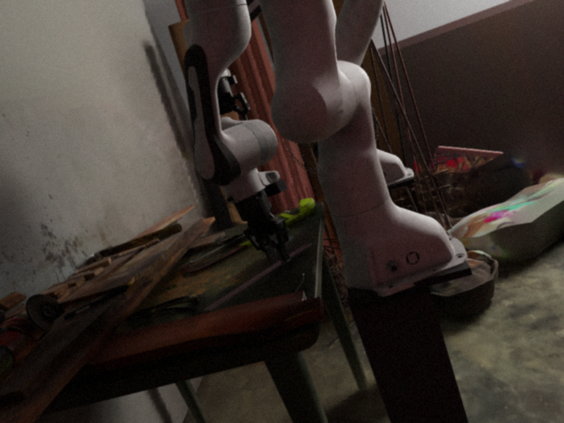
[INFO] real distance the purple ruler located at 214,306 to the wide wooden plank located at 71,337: 0.9 feet
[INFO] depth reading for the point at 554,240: 6.9 feet
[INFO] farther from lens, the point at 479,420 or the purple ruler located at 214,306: The point at 479,420
